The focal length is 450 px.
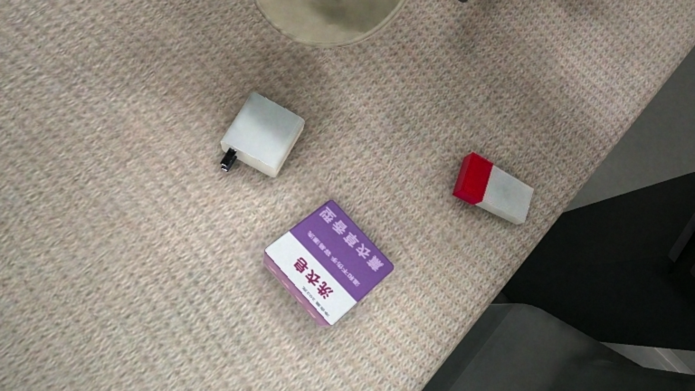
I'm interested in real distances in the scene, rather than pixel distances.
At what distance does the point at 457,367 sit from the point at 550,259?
0.199m

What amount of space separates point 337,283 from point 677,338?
0.442m

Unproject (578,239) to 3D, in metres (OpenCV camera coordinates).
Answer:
(0.314, 0.060, 0.609)

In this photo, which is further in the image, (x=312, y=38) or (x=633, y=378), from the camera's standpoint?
(x=633, y=378)

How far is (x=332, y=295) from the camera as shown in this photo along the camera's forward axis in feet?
1.028

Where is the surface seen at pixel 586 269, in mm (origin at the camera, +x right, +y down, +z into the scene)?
(289, 89, 542)

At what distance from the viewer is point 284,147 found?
353 millimetres

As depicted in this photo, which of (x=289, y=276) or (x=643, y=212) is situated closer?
(x=289, y=276)

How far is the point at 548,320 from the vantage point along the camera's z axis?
585 millimetres

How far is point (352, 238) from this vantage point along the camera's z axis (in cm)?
32.6

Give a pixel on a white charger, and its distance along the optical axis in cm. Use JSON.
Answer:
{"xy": [261, 132], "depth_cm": 35.2}

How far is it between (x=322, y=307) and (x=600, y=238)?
0.420 meters

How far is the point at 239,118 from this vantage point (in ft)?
1.154

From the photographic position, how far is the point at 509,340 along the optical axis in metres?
0.585

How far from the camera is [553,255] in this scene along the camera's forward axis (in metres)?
0.632

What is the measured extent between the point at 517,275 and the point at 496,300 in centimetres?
9.3

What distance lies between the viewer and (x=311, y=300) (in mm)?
310

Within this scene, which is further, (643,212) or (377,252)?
(643,212)

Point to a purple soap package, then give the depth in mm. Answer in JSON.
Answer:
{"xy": [318, 252], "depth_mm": 319}
